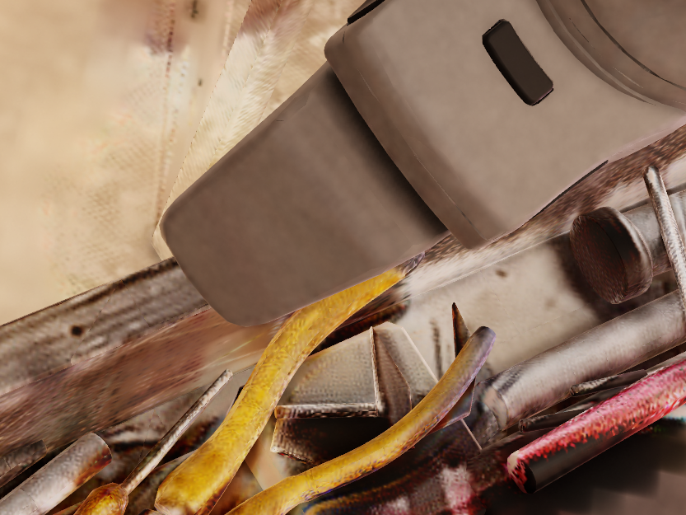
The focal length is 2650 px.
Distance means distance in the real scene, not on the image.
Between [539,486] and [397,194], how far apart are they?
153 mm

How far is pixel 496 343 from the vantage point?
0.838m

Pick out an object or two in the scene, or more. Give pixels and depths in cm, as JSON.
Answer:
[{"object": "red screwdriver", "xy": [651, 406], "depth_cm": 79.2}]

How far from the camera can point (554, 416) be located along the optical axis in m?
0.789

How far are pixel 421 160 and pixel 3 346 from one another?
5.80 inches

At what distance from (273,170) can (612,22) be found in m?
0.091

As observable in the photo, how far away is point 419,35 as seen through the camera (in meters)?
0.633

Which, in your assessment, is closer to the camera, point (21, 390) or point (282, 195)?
point (282, 195)

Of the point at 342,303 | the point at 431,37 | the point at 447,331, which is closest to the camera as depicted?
the point at 431,37

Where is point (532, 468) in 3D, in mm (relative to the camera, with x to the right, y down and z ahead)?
(55, 61, 770)

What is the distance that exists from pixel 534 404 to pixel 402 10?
0.660ft

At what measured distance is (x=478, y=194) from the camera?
25.00 inches

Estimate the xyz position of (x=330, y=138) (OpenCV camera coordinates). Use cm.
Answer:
(-0.3, -2.9, 64.8)

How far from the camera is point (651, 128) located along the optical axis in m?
0.657

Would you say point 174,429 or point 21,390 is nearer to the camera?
point 21,390

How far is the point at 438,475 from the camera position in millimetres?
777

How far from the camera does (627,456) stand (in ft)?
2.603

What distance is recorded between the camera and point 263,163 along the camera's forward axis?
2.148 ft
